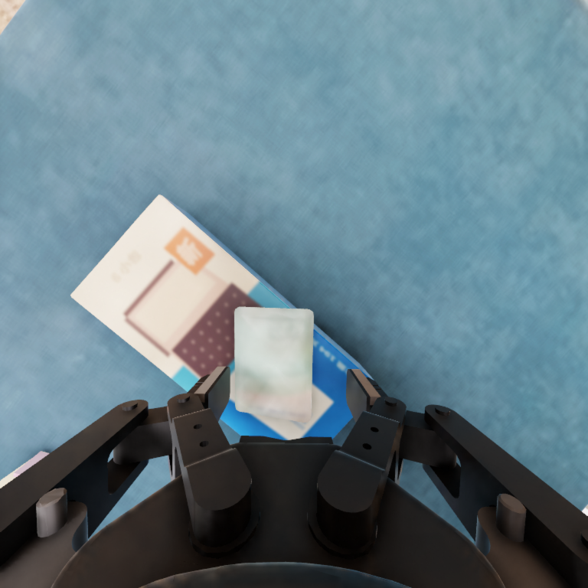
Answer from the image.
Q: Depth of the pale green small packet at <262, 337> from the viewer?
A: ~6.4 in.
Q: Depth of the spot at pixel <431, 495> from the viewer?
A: ~9.2 in.
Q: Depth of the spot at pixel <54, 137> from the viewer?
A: ~7.9 in.
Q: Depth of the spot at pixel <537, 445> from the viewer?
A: ~9.2 in.
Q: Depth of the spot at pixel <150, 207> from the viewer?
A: ~6.3 in.
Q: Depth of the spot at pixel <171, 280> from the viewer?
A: ~6.4 in.
